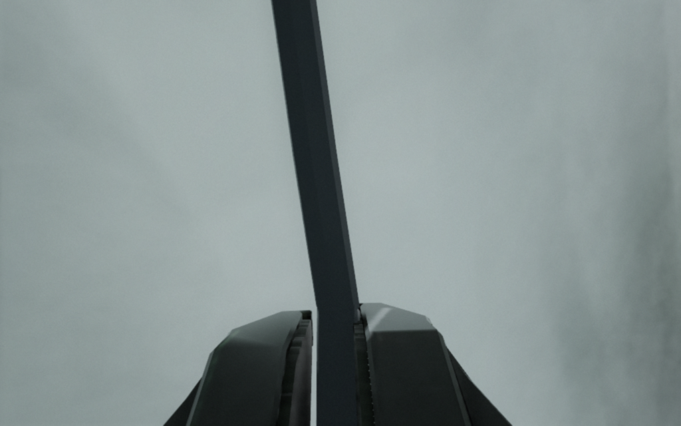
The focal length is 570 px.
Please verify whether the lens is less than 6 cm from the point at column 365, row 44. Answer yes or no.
No
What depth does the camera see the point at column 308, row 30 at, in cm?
7 cm or so.
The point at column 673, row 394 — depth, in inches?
12 in from the camera.
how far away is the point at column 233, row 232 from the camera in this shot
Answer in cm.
Roughly 12 cm from the viewpoint.
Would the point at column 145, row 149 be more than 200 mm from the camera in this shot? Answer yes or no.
No
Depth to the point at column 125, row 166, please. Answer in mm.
I'd say 106 mm.
